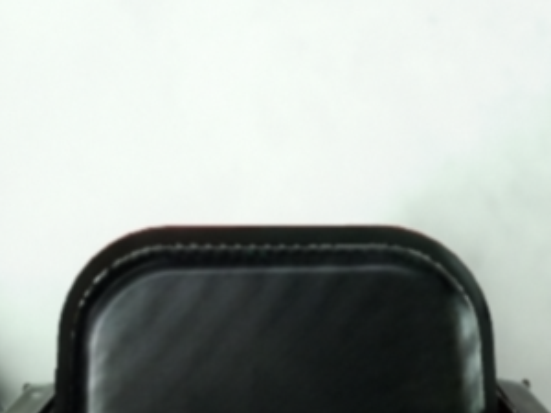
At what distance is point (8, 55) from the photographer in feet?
0.783

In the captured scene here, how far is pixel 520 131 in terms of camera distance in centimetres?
23.8

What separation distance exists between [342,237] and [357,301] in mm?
14

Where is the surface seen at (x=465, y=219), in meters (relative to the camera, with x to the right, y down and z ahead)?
(0.049, 0.003, 0.235)

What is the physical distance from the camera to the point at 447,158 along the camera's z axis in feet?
0.776

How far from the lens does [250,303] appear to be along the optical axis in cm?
14.3

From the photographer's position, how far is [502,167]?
236 millimetres

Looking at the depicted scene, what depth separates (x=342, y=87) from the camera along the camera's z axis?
9.39 inches

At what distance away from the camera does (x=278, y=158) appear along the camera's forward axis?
23.6 centimetres

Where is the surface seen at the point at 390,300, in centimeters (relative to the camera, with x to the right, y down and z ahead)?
(1.8, 1.5, 14.3)

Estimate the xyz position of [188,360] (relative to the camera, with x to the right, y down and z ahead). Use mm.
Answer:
(-13, 24, 142)

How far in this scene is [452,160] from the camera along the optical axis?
0.236 metres

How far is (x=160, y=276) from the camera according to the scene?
0.144m
